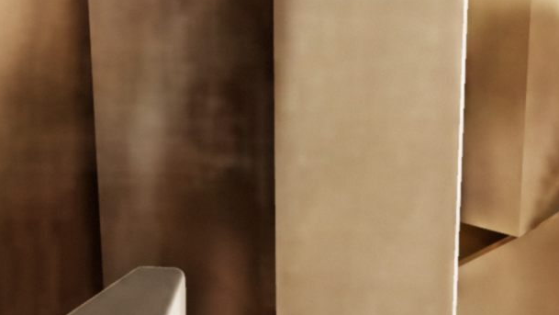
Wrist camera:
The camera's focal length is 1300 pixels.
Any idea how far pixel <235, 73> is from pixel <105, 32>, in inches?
0.6 inches
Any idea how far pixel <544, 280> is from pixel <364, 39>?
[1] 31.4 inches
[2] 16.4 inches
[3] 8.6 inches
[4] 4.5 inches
[4] 4.5 inches
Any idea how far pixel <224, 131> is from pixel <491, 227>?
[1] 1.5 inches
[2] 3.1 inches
[2] 3.1 inches
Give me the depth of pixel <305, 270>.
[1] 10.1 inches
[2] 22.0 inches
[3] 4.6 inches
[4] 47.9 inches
[3] 4.6 inches
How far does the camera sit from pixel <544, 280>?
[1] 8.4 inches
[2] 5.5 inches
[1] 8.4 inches
